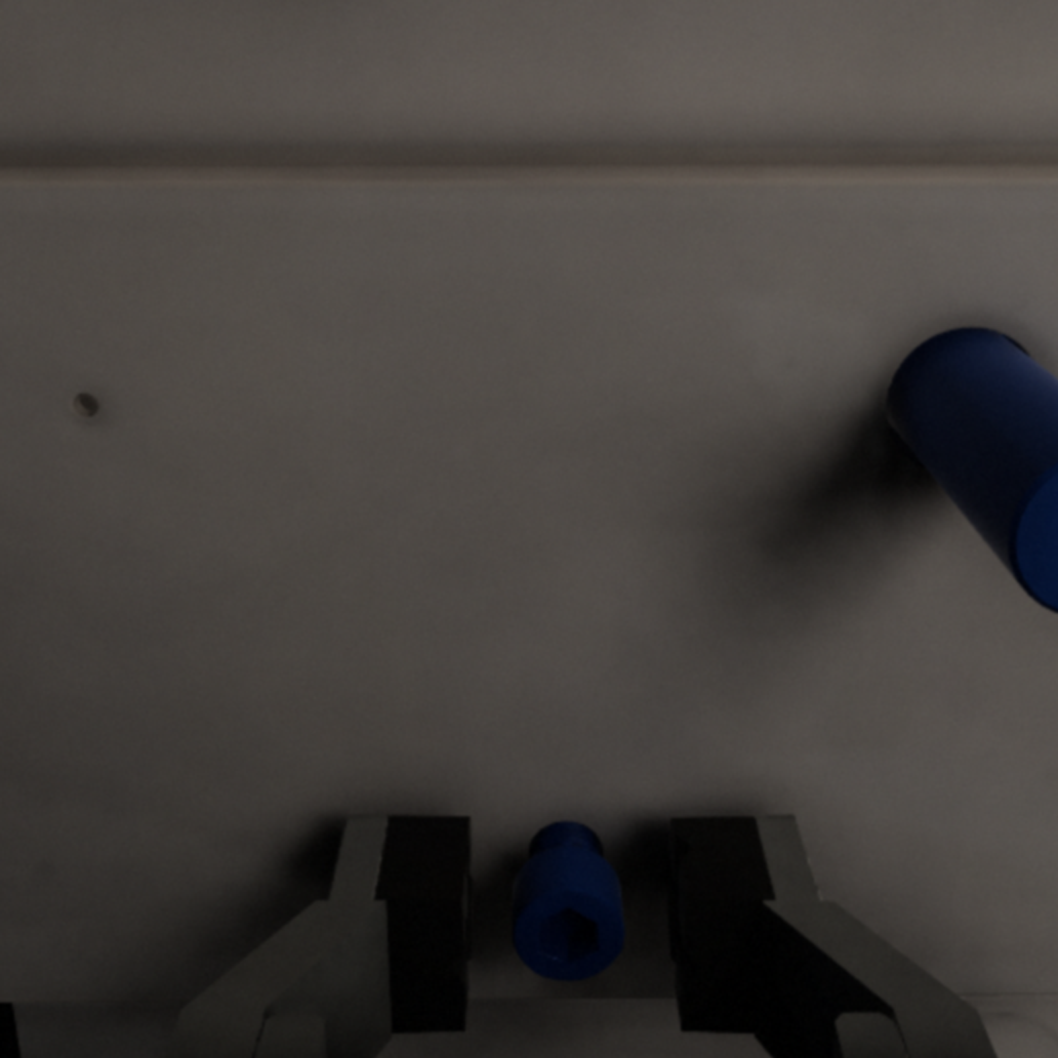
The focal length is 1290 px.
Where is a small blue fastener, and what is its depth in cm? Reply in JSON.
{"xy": [556, 942], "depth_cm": 14.9}
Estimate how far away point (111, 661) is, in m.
0.151
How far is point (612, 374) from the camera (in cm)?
14.1
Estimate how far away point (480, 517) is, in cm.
14.6
